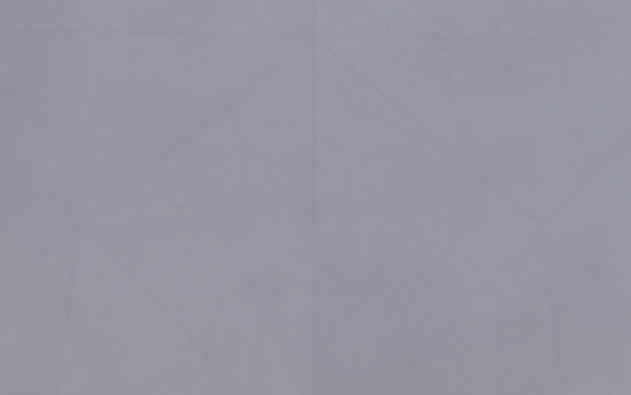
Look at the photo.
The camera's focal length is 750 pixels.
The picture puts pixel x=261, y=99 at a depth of 18 cm.
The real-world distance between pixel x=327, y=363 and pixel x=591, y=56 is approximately 10 cm.
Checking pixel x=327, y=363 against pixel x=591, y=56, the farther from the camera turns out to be pixel x=591, y=56.
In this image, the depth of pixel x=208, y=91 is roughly 18 cm.
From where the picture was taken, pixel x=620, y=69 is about 19 cm away.
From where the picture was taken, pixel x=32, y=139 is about 18 cm away.
